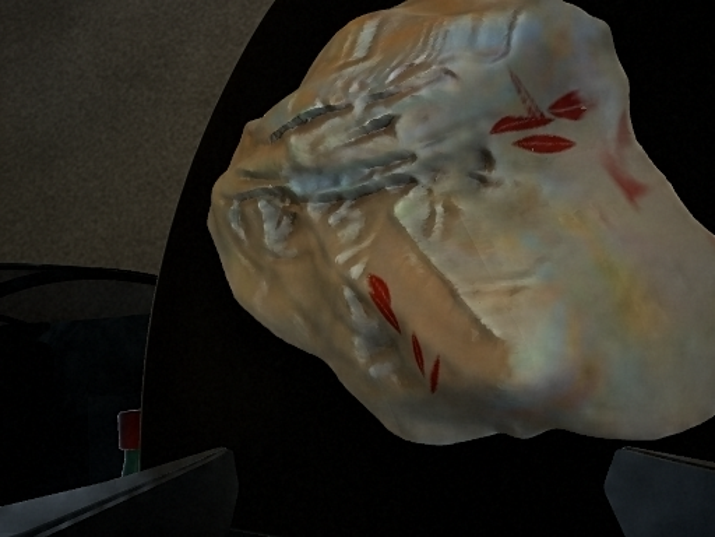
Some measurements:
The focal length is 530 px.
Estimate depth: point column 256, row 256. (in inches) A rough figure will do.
12 in
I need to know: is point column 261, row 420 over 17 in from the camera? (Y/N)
N
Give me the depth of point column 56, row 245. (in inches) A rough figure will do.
36 in
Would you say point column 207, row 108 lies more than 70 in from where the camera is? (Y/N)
N
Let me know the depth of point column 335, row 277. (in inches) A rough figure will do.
10 in
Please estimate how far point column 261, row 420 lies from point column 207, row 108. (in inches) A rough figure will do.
28 in
